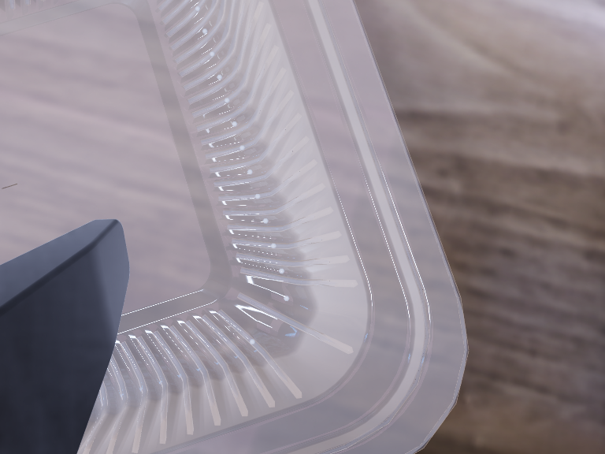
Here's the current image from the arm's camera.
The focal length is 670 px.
<question>What's the spacing between the jaw tips and the spot at pixel column 413, row 123, in cm?</question>
<answer>3.8 centimetres.</answer>
<question>The spot at pixel column 426, row 72: lateral and vertical shift needed to align the TCP, in cm?</question>
<answer>1.2 centimetres right, then 1.7 centimetres up.</answer>
<question>Figure out if the end effector must move up or down in its own image frame to point at the spot at pixel column 550, row 42.</question>
<answer>Up.</answer>
<question>left or right of the jaws: the spot at pixel column 550, row 42</question>
<answer>Right.</answer>
<question>Would the hand remain short of the spot at pixel column 550, row 42 following a 3 centimetres forward move along its axis?</question>
<answer>Yes.</answer>
<question>Looking down the gripper's axis, how far ahead of the tips is the spot at pixel column 426, row 72, in cm?</question>
<answer>4.2 centimetres.</answer>
